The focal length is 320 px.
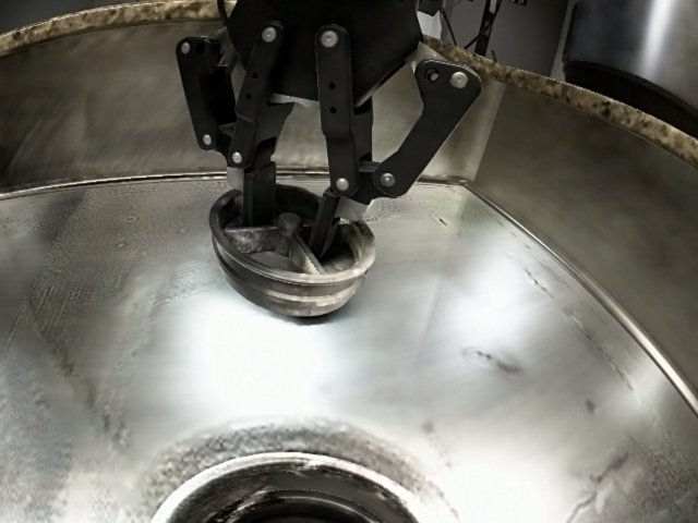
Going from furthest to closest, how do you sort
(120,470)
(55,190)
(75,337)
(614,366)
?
1. (55,190)
2. (614,366)
3. (75,337)
4. (120,470)

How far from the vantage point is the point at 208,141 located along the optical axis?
13.1cm

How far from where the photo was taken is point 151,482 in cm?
7.2

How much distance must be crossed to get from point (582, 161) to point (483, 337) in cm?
18.4

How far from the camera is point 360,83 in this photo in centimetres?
10.4

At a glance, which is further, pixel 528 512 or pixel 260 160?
pixel 260 160

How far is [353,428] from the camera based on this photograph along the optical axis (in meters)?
0.107

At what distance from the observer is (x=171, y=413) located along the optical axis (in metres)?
0.094

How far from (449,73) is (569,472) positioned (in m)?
0.166

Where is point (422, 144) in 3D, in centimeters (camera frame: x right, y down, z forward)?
(2.7, -4.2, 10.7)

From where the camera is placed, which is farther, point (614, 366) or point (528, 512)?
point (614, 366)

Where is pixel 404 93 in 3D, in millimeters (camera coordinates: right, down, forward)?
(51, -156, 262)

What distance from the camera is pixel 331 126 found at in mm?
109

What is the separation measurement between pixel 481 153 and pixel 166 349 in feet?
1.123

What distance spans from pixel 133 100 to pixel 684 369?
0.463 meters

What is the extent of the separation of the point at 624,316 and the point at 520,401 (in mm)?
147

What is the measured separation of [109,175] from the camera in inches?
8.25

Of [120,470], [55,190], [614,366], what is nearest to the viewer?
[120,470]

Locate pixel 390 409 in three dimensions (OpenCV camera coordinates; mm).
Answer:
(17, 59, 116)

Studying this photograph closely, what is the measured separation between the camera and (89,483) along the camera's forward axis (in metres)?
0.061

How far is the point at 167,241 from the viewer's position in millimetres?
170

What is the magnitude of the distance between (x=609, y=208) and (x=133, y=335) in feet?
1.050

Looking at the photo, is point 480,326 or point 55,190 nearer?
point 480,326
